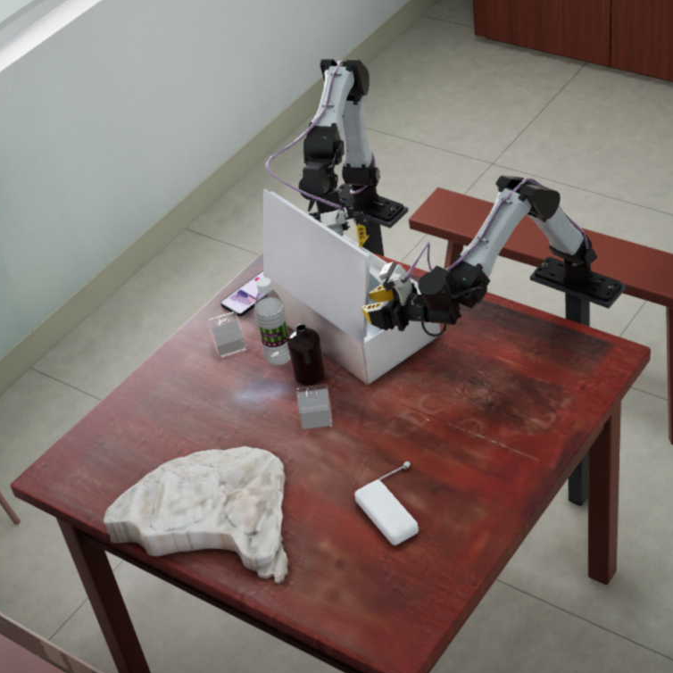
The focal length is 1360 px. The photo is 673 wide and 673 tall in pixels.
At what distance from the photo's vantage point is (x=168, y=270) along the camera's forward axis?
4677mm

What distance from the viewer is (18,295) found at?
424.7cm

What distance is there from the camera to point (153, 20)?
4366 millimetres

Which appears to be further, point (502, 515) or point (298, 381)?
point (298, 381)

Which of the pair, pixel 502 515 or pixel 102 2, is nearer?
pixel 502 515

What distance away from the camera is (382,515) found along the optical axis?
2707mm

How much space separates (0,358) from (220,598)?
6.055 feet

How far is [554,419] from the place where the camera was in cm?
288.3

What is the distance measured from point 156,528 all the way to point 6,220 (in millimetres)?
1700

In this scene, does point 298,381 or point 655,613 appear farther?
point 655,613

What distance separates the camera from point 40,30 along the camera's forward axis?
4044mm

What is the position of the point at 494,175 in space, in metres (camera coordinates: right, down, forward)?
(0.565, -0.575, 4.847)

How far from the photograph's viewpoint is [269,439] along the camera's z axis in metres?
2.94

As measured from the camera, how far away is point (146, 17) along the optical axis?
170.63 inches

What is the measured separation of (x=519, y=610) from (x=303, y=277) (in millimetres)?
1091

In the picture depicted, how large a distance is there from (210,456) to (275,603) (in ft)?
1.34

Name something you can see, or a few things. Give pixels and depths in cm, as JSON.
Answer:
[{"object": "clear square container", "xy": [307, 396], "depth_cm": 292.1}, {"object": "clear plastic water bottle", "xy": [273, 350], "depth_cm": 306.8}, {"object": "dark brown glass bottle", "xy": [303, 372], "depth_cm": 302.1}, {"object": "white power bank", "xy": [402, 528], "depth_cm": 267.6}, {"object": "irregular cream slab", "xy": [195, 488], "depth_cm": 280.4}]

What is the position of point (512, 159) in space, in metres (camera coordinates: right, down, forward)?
(0.636, -0.640, 4.905)
